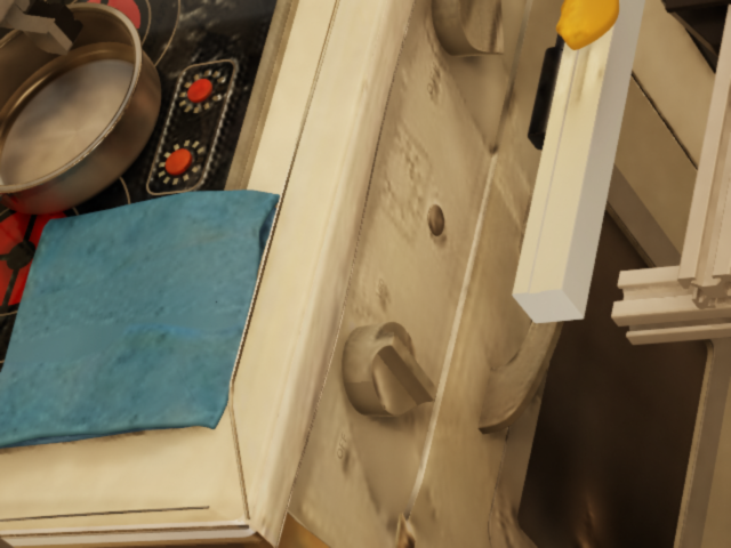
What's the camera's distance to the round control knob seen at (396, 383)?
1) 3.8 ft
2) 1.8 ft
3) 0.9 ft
1)
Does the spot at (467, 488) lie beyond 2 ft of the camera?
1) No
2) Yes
2)
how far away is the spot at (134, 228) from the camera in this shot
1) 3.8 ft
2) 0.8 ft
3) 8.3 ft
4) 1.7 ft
1)
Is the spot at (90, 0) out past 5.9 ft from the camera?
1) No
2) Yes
1)
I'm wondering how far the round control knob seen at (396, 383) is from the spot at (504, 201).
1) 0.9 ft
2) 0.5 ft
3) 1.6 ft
2)
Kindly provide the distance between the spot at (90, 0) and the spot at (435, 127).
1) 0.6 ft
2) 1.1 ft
1)
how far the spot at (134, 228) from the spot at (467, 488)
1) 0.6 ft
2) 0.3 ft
1)
